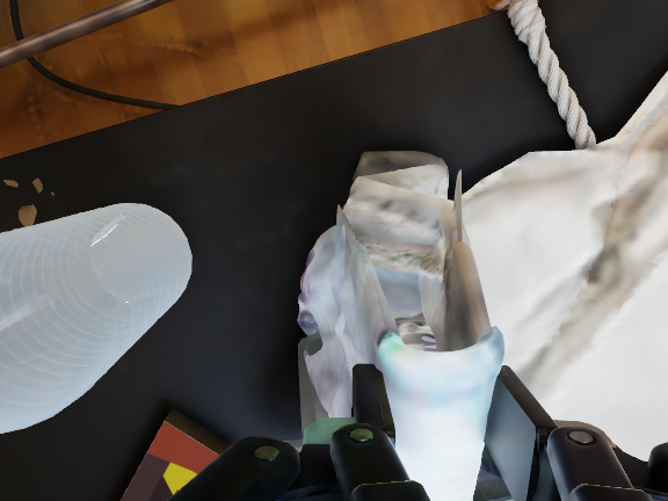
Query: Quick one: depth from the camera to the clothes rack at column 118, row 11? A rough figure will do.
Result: approx. 64 centimeters
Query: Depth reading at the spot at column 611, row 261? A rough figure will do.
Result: approx. 29 centimeters
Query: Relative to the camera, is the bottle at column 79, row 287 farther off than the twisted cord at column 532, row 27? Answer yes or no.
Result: no
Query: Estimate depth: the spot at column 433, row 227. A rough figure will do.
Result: approx. 26 centimeters
